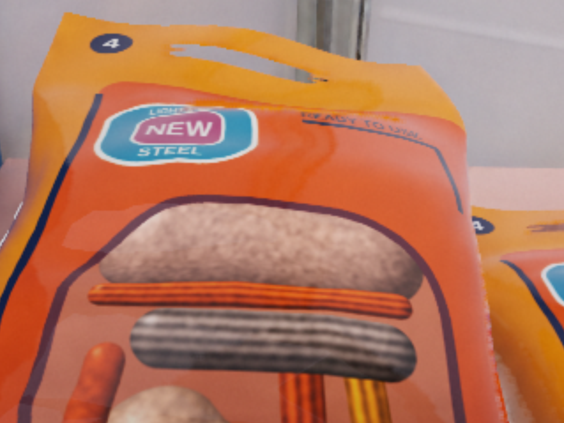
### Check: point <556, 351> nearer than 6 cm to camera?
No.

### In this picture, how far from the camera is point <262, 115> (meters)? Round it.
Around 0.12 m.

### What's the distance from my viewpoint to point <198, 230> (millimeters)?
Around 98 mm.

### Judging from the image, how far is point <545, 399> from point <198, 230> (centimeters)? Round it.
Around 7 cm.

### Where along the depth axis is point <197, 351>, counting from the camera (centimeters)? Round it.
Around 8 cm.

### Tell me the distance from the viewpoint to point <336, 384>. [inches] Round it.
Around 3 in.

